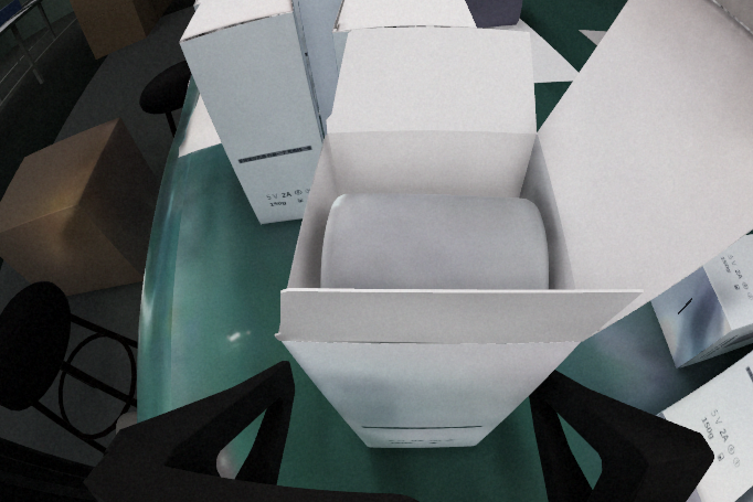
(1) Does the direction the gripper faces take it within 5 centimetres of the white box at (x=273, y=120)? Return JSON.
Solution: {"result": false}
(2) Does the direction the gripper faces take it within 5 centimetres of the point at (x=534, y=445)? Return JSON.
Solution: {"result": false}
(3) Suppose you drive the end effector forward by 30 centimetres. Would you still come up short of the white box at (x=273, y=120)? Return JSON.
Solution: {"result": false}
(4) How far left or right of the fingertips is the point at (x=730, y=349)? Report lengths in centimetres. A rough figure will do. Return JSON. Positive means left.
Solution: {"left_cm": -25}
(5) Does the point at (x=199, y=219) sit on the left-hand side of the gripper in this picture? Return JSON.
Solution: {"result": true}
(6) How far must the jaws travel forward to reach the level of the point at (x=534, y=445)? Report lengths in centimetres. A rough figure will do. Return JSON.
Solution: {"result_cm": 5}
